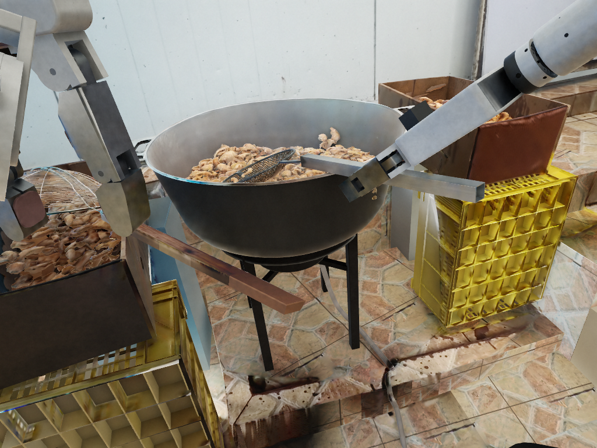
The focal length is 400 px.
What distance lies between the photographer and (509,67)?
41.3 centimetres

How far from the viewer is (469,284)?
3.713 feet

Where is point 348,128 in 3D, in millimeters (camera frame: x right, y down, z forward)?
(146, -278, 1152)

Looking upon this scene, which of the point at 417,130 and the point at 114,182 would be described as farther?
the point at 417,130

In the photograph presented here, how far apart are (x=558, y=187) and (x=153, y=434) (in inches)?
43.98

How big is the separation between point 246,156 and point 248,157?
2.0 centimetres

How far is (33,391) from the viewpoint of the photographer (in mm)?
653

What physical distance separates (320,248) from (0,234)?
2.165ft

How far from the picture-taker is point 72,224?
84.5 cm

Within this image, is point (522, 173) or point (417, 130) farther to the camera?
point (522, 173)

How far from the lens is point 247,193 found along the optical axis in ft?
2.324

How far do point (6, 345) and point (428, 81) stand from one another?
1332 millimetres

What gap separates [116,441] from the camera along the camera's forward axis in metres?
0.757

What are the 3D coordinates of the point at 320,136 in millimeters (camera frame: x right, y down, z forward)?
(65, -259, 1175)

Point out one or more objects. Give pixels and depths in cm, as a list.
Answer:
- wire skimmer [284, 299]: 54.0 cm
- grey hose [403, 441]: 104.9 cm
- long grey metal utensil [348, 170]: 65.4 cm
- bright yellow plastic crate [460, 232]: 102.5 cm

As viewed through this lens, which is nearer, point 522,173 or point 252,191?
point 252,191

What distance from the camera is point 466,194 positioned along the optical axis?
1.630 ft

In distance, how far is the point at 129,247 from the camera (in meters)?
0.665
